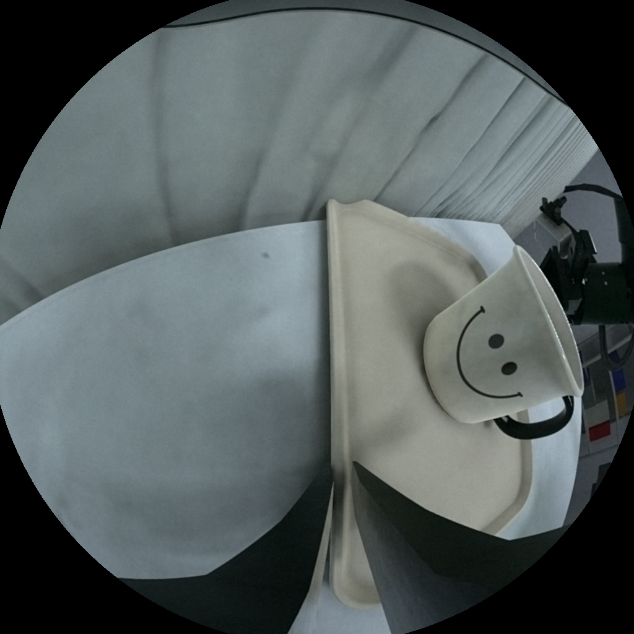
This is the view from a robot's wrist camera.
> How far from the camera would you say the cream mug located at <505, 343> is?
A: 3 cm
B: 7 cm
B
> Need the closer of the spot at pixel <405, 340> and the spot at pixel <215, 397> to the camera.
A: the spot at pixel <405, 340>
B: the spot at pixel <215, 397>
B
> From this vantage point, how far off is the spot at pixel <393, 231>?
A: 9 cm
B: 17 cm
C: 31 cm
D: 5 cm
B
> Find the depth of the spot at pixel <278, 477>.
A: 13 cm
B: 7 cm
C: 4 cm
B
> Report the depth value at the spot at pixel <235, 132>.
A: 7 cm
B: 13 cm
C: 23 cm
D: 4 cm
A
> Tell me the distance between the camera and the spot at pixel <198, 152>.
A: 5 cm
B: 7 cm
B
